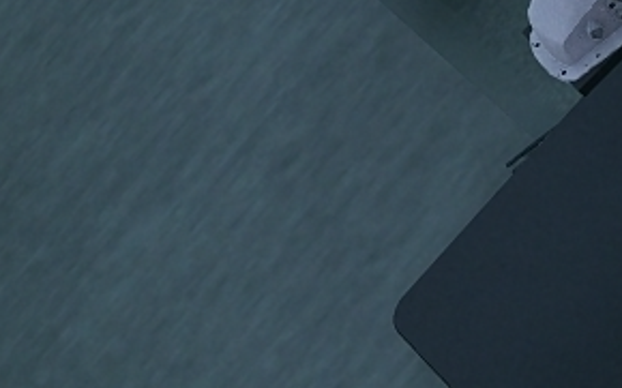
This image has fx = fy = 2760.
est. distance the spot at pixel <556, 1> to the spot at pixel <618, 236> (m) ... 0.74
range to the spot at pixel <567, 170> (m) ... 4.58
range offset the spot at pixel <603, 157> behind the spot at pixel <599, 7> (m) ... 0.75
